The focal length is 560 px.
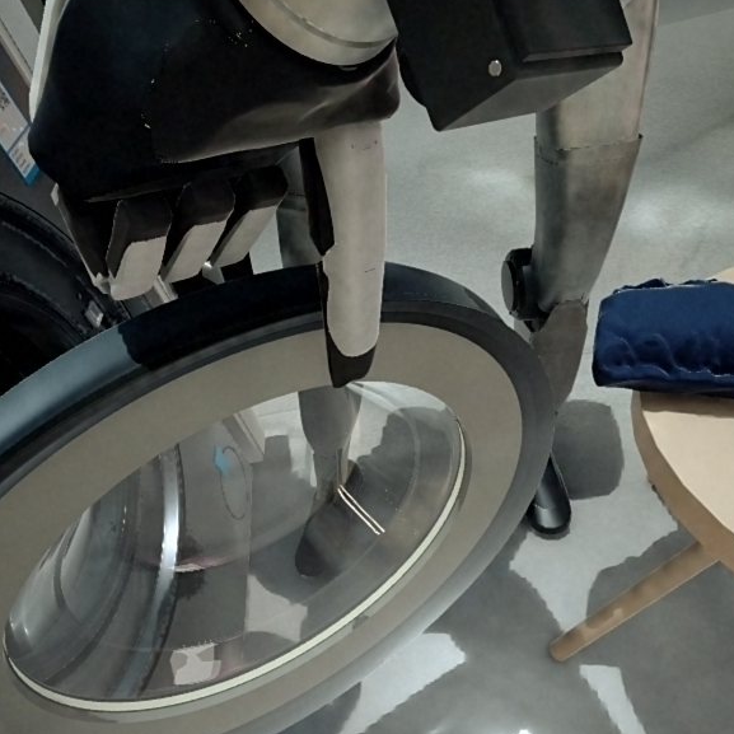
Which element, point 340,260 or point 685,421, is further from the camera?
point 685,421

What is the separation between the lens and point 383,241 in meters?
0.199

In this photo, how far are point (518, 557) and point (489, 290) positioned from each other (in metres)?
0.615

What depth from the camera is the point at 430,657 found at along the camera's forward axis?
0.763m

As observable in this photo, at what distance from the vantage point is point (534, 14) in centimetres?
8.4

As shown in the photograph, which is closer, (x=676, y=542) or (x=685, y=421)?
(x=685, y=421)

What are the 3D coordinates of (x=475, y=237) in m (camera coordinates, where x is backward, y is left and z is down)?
(-1.388, -0.267, -0.321)

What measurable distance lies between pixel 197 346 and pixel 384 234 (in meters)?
0.088

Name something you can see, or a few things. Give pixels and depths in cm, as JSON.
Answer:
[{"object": "stool", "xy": [709, 458], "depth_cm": 38.9}, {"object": "dark blue clothes", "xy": [727, 349], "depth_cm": 39.5}]

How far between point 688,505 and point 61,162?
411mm

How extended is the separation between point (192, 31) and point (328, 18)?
0.031 meters

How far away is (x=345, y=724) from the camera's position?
28.66 inches

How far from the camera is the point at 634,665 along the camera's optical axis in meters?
0.709

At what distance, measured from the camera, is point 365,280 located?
7.92 inches

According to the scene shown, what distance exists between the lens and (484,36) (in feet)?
0.279

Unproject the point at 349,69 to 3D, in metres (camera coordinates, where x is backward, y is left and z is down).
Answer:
(-0.131, 0.004, -0.069)

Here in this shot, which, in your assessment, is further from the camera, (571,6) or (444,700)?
(444,700)

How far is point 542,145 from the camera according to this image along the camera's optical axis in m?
0.514
